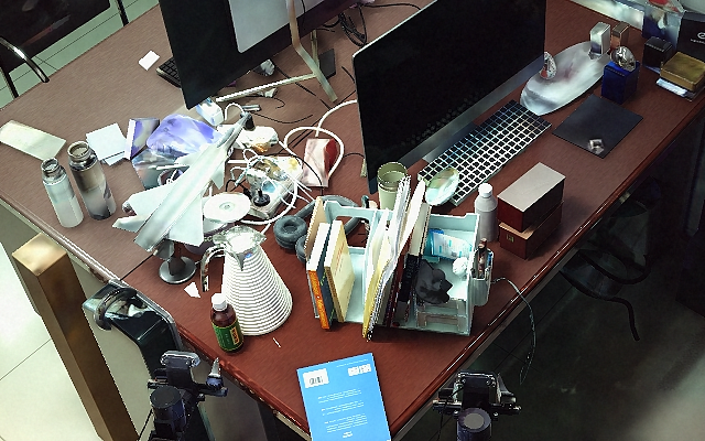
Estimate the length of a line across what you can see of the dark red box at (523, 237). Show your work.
True size ≈ 16.0 cm
Edge pixels: (500, 246), (559, 224)
Size in the image = sqrt((559 - 500)^2 + (246 - 224)^2) = 63 px
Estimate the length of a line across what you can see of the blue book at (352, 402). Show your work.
True size ≈ 16.5 cm
Edge pixels: (306, 413), (381, 396)
Size in the image = sqrt((381 - 306)^2 + (413 - 396)^2) = 77 px
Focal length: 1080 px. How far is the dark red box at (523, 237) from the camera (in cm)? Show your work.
Distance from the camera = focal length * true size / size in the image = 1080 * 16.0 / 63 = 274.3 cm
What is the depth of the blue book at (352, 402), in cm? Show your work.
Distance from the camera = focal length * true size / size in the image = 1080 * 16.5 / 77 = 231.4 cm
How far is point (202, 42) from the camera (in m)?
2.761
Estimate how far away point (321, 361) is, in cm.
242.3
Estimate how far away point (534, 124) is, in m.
2.848
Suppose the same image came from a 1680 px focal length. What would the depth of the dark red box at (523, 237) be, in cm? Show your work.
Distance from the camera = focal length * true size / size in the image = 1680 * 16.0 / 63 = 426.7 cm
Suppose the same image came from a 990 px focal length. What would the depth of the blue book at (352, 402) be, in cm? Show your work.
Distance from the camera = focal length * true size / size in the image = 990 * 16.5 / 77 = 212.1 cm
